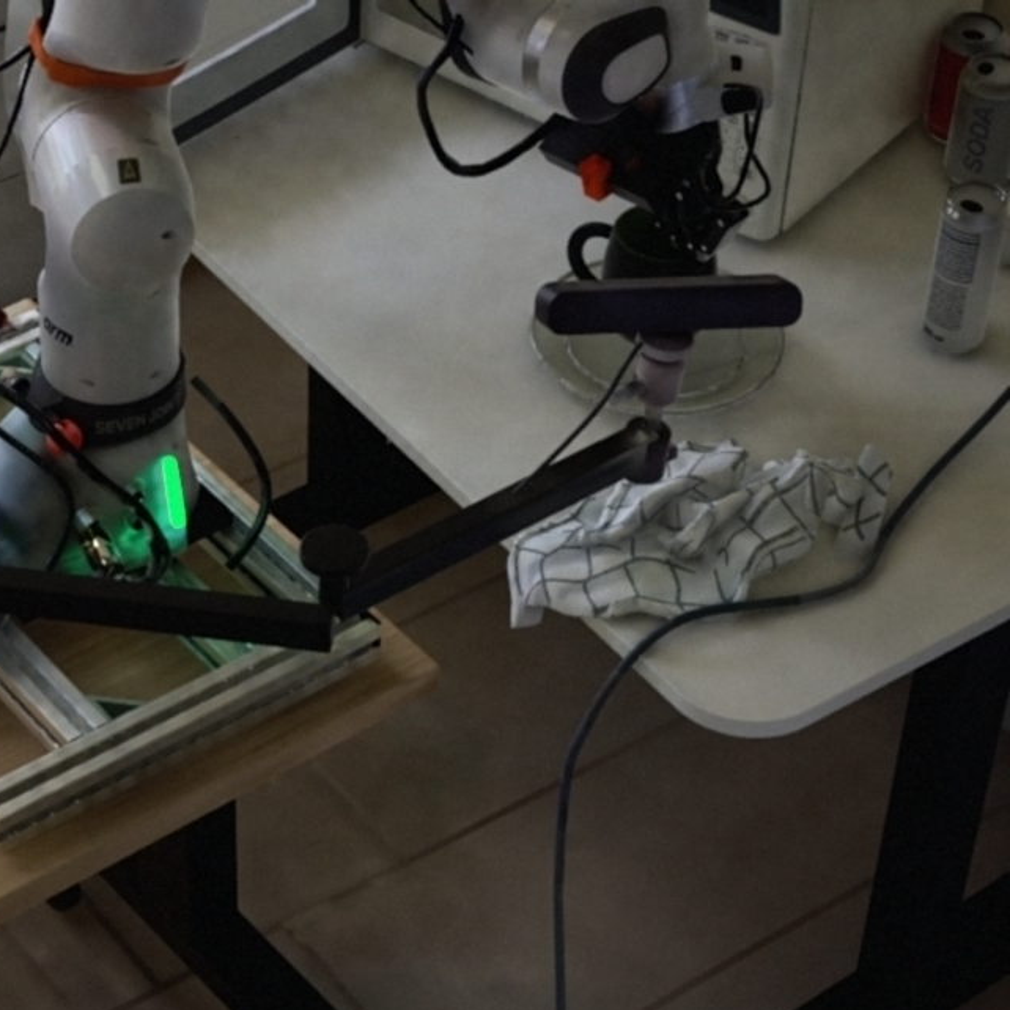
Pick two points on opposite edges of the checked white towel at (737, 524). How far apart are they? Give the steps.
Physical size ~ 31.1 cm
Edges: (516, 540), (882, 515)
Apparent size = sqrt((882 - 516)**2 + (540 - 515)**2) = 367 px
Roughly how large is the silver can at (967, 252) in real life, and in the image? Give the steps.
Physical size ~ 15.9 cm
Edges: (949, 352), (980, 181)
Apparent size = sqrt((980 - 949)**2 + (352 - 181)**2) = 174 px
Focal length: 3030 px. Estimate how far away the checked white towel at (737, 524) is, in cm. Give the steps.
Depth = focal length * physical size / apparent size = 3030 * 31.1 / 367 = 256.8 cm
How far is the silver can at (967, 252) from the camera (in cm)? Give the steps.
Depth = focal length * physical size / apparent size = 3030 * 15.9 / 174 = 276.9 cm
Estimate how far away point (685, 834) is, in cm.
334.0
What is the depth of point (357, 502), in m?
3.679
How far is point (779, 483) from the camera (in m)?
2.528
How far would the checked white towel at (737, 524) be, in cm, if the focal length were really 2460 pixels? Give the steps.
Depth = focal length * physical size / apparent size = 2460 * 31.1 / 367 = 208.5 cm
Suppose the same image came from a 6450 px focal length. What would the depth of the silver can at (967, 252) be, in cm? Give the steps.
Depth = focal length * physical size / apparent size = 6450 * 15.9 / 174 = 589.4 cm
